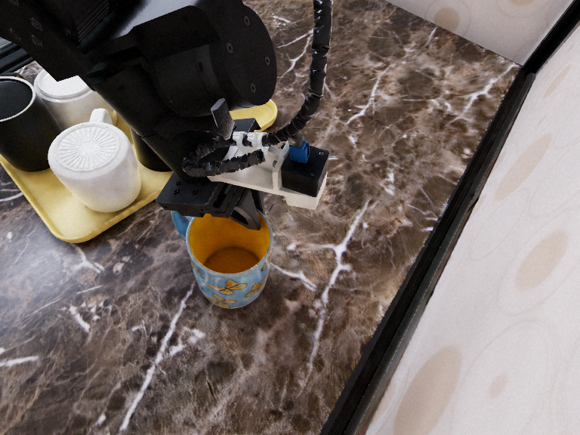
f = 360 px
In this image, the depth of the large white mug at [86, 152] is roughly 44 cm.
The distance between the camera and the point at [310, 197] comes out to 29 cm.
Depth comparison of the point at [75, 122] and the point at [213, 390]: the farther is the point at [75, 122].
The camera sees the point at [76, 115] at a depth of 50 cm.
